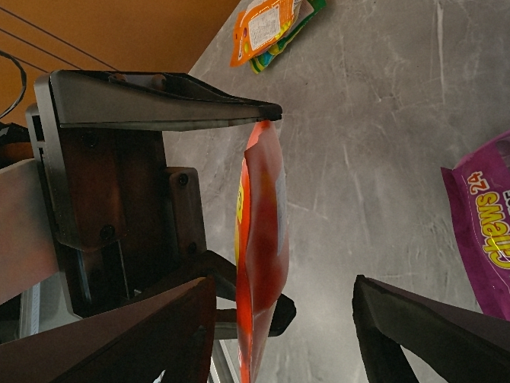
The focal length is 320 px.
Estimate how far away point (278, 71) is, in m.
0.502
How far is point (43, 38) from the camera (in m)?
0.587
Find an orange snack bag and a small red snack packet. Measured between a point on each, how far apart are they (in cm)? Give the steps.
Orange snack bag: at (265, 24), depth ≈ 47.4 cm
Small red snack packet: at (257, 245), depth ≈ 7.9 cm
Difference across the image ≈ 22.4 cm
Depth difference = 47.4 − 7.9 = 39.5 cm
Distance = √(difference across the image² + depth difference²) = √(22.4² + 39.5²) = 45.4 cm
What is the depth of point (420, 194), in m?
0.308
